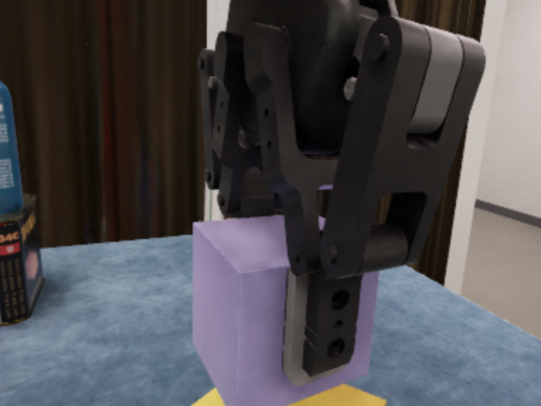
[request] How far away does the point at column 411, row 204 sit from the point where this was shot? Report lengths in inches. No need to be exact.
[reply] 4 inches
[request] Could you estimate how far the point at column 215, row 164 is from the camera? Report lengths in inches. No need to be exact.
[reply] 7 inches
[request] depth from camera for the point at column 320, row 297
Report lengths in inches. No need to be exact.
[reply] 5 inches
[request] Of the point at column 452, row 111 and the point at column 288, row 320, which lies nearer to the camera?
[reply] the point at column 452, row 111
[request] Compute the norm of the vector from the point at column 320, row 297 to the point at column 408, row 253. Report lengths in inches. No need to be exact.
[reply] 1 inch
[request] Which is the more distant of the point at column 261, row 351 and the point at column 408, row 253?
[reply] the point at column 261, row 351
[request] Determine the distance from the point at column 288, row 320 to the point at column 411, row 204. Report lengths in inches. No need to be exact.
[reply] 2 inches
